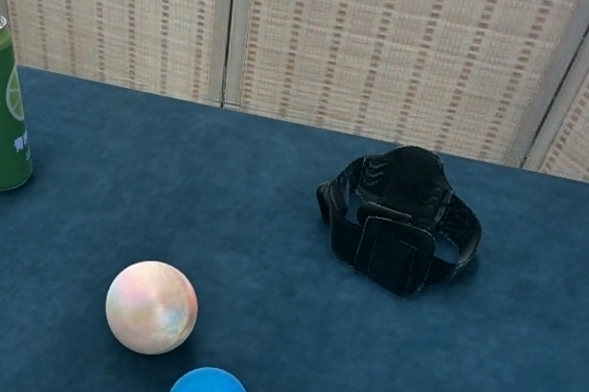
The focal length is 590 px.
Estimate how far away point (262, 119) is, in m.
0.69
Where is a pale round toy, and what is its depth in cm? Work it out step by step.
Pixel: (158, 300)
Endpoints: (151, 261), (151, 354)
Size in pixels = 354 - 261 = 93 px
Real size ~ 6.2 cm
Depth = focal length * real size / size in pixels = 590 * 6.2 / 93 = 39.3 cm
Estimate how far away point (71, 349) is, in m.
0.41
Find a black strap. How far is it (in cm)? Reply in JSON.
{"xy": [392, 247], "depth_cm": 46.9}
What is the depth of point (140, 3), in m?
0.97
